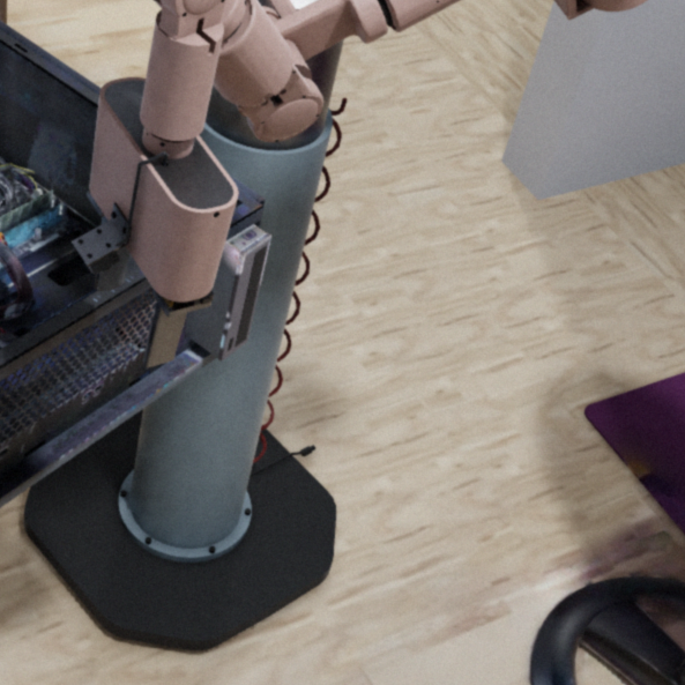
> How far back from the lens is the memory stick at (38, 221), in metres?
1.57 m.
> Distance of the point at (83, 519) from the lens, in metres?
2.27 m.
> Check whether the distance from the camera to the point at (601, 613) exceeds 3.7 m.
No.
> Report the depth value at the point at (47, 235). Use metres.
1.57 m.
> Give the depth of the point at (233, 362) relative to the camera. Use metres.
1.98 m.
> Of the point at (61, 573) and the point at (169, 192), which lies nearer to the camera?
The point at (169, 192).
